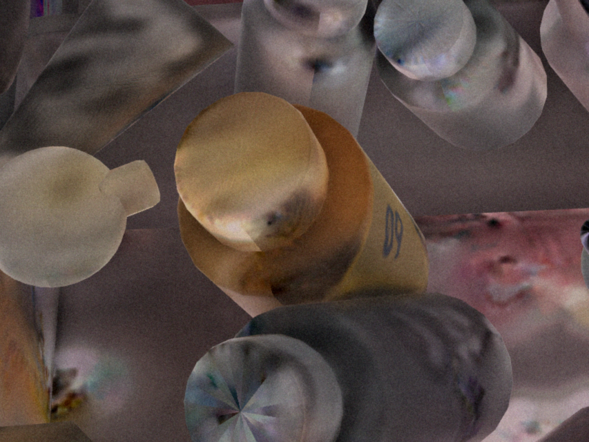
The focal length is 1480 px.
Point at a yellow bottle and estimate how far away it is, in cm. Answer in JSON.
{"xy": [239, 169], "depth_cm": 29.1}
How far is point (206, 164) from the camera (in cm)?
29.4
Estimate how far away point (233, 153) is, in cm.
29.3
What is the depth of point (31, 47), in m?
0.378
